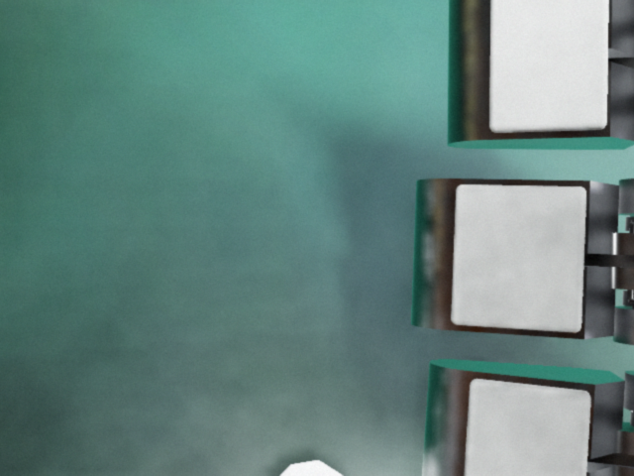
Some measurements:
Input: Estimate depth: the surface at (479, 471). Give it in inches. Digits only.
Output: 5.3
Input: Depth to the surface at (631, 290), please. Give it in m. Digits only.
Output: 0.141
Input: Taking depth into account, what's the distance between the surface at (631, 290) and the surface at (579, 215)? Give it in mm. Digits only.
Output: 20
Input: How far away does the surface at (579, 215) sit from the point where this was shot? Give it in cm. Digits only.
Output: 13.4
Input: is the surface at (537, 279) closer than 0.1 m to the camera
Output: No
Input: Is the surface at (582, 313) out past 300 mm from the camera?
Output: No
